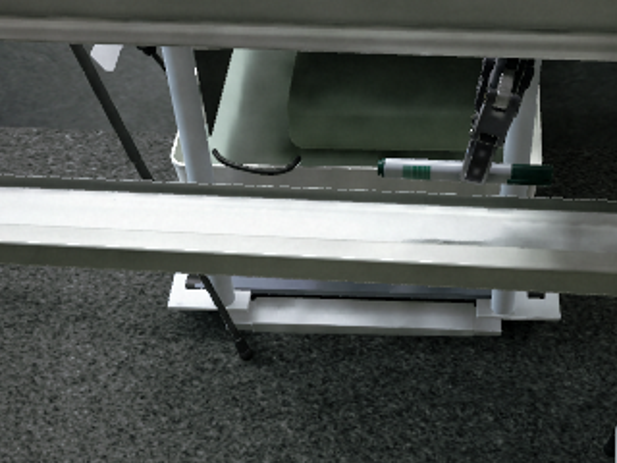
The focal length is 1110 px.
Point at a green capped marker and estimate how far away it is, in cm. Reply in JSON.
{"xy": [454, 174], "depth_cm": 91.4}
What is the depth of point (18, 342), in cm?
178.0
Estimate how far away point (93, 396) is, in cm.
169.9
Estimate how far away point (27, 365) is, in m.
1.747
